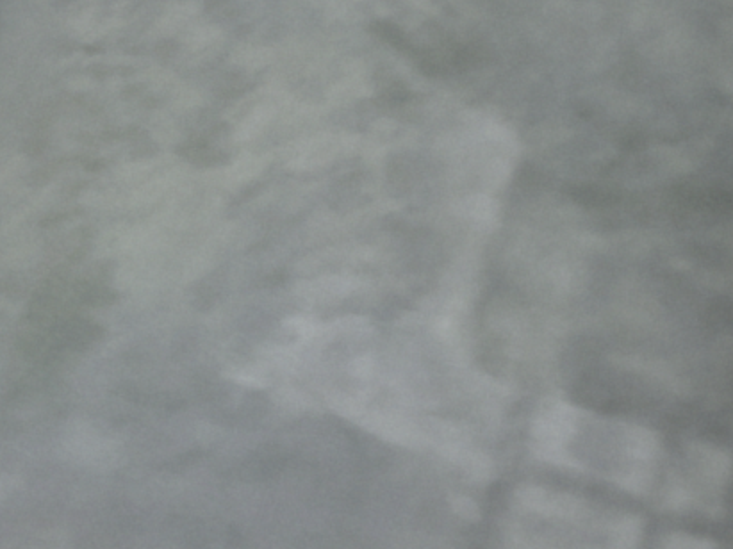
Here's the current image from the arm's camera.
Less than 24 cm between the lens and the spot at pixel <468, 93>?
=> Nope.
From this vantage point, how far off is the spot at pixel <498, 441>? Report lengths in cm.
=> Around 36.8 cm.
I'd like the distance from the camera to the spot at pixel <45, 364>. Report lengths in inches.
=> Around 15.0 in.
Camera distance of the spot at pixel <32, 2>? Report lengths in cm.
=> Around 44.4 cm.
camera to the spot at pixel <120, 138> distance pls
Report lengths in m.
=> Around 0.418 m.
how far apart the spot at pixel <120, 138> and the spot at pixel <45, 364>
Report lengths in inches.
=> Around 2.4 in.
